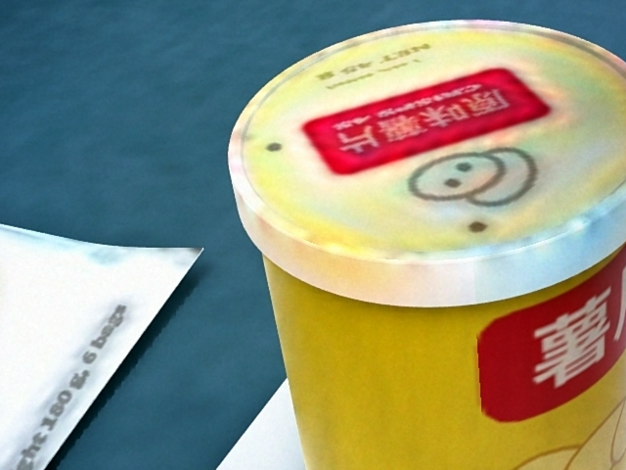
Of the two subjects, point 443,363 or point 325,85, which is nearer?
point 443,363

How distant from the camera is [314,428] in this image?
0.704 feet

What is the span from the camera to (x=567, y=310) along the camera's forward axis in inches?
7.23

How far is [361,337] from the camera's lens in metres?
0.187

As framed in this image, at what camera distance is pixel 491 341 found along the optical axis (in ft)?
0.597

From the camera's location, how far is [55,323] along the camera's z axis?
1.011 feet

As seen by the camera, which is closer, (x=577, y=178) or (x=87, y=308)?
(x=577, y=178)

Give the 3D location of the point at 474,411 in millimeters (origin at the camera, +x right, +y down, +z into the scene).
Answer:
(26, 28, 191)

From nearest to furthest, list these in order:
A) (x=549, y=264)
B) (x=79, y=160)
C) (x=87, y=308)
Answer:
1. (x=549, y=264)
2. (x=87, y=308)
3. (x=79, y=160)

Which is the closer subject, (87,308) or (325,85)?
(325,85)

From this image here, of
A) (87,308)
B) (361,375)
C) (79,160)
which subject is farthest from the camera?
(79,160)

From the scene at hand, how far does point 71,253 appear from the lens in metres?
0.328

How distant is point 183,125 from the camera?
391 mm

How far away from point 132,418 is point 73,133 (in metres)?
0.137

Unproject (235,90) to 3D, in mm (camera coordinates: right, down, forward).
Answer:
(-26, -49, 404)

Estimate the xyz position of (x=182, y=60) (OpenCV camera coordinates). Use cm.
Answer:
(-4.6, -6.2, 42.6)

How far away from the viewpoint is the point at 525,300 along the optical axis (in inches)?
7.02

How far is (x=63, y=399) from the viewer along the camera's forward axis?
0.948 feet

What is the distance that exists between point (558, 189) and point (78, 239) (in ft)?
0.655

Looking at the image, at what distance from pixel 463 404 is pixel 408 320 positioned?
0.019 m

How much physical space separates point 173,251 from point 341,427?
129 mm

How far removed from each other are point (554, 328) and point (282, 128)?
0.056 meters
